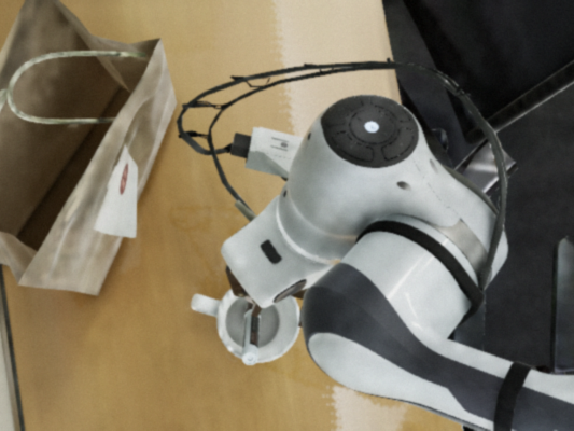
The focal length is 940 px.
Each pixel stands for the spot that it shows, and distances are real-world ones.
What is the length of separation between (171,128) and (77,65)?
0.189m

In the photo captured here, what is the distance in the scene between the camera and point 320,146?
26.58 inches

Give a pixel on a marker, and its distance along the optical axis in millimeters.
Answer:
(249, 338), 1056 millimeters

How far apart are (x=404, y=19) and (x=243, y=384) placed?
3.873 ft

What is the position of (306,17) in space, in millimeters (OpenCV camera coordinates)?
(25, -254, 1213)

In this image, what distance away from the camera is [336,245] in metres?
0.751

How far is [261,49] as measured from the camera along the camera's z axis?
119.9cm

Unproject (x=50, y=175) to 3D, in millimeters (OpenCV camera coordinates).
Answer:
(-279, -48, 1108)

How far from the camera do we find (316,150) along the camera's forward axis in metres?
0.680

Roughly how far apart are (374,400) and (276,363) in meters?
0.130

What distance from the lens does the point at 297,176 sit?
71.3cm

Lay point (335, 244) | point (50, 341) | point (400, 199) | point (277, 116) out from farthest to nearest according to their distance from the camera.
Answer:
point (277, 116)
point (50, 341)
point (335, 244)
point (400, 199)

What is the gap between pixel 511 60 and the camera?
1308 mm

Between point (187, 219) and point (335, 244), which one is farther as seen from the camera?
point (187, 219)

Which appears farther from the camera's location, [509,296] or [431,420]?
[509,296]

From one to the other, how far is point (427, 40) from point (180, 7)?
57.5cm

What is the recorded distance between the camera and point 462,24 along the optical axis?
1.392 m

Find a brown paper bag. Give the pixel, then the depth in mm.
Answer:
(40, 120), 795 mm

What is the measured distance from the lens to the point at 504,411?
0.608m
